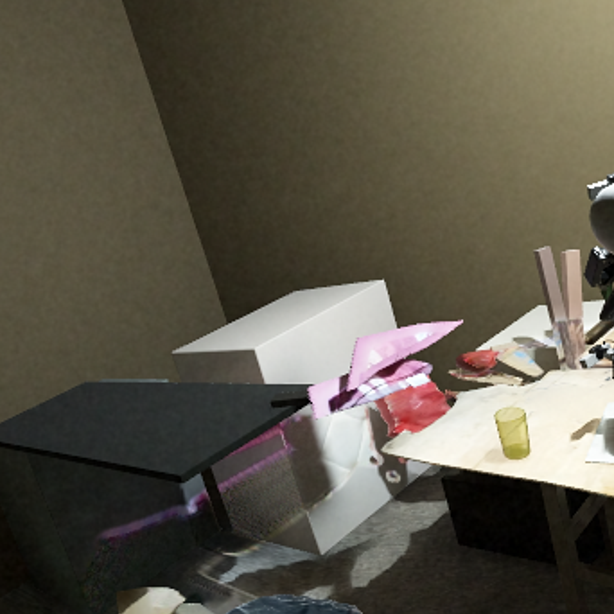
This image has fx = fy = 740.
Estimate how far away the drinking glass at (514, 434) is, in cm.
152.1
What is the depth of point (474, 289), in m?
2.512
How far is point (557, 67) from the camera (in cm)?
204.7
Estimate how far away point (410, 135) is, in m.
2.468
